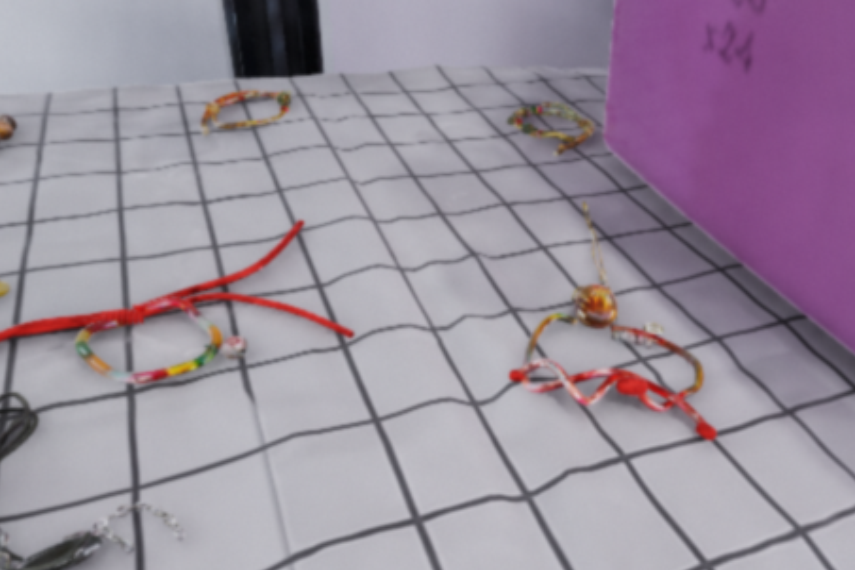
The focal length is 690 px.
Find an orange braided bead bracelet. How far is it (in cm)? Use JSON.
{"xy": [284, 97], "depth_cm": 46.9}
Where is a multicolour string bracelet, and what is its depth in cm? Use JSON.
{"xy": [229, 346], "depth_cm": 26.6}
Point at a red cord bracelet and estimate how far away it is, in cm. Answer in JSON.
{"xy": [591, 299], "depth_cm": 30.1}
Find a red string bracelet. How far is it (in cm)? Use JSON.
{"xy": [48, 325], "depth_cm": 26.7}
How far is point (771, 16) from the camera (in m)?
0.285
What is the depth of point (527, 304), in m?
0.315
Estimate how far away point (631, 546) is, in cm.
21.2
